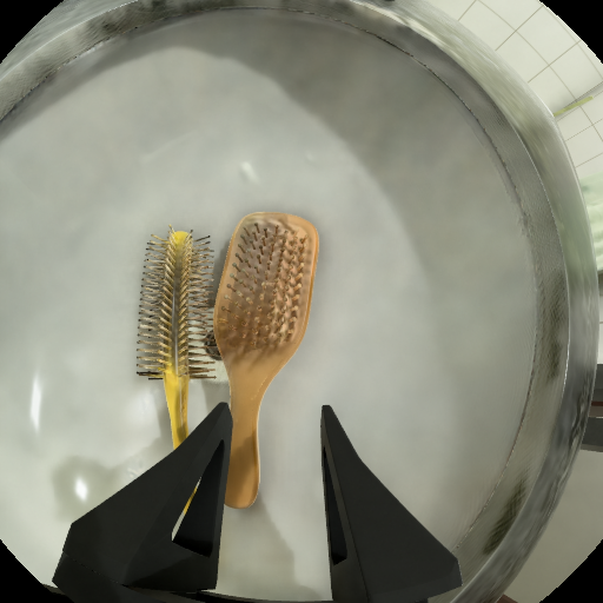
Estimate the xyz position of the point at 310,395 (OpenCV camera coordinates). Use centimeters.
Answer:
(0.6, 6.0, 16.3)

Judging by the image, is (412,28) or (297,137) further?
(297,137)

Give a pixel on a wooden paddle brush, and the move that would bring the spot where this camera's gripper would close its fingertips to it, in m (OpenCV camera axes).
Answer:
(276, 262), offset (-0.004, -0.069, 0.054)

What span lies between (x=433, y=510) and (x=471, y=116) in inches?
8.53

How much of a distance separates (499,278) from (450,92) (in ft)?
0.393

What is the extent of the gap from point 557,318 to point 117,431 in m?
0.253

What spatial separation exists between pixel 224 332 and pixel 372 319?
92 mm

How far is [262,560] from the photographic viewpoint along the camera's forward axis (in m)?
0.096

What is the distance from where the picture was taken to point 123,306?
0.150m

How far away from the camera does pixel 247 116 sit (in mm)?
149

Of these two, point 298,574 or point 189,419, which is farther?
point 189,419

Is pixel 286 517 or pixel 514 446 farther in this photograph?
pixel 286 517

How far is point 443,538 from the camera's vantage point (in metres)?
0.070

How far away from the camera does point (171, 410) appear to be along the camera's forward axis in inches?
4.55

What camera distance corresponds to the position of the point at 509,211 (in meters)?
0.110

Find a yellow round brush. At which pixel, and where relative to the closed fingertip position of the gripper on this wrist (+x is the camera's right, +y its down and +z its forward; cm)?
(173, 375), offset (-5.4, -0.8, 1.9)

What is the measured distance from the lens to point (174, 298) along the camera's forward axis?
0.436ft

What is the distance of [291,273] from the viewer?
0.154 m

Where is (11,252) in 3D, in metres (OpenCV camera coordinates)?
(-0.158, -0.027, 0.079)
